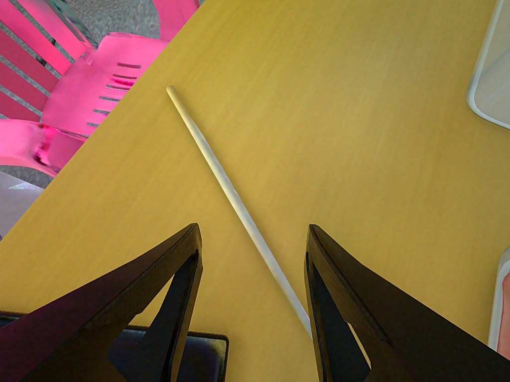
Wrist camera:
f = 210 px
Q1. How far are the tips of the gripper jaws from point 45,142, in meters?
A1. Approximately 0.269m.

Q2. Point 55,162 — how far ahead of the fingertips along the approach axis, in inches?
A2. Approximately 5.3in.

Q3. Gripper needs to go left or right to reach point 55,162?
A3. Left.

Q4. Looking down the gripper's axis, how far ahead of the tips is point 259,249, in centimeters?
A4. Approximately 2.3cm.

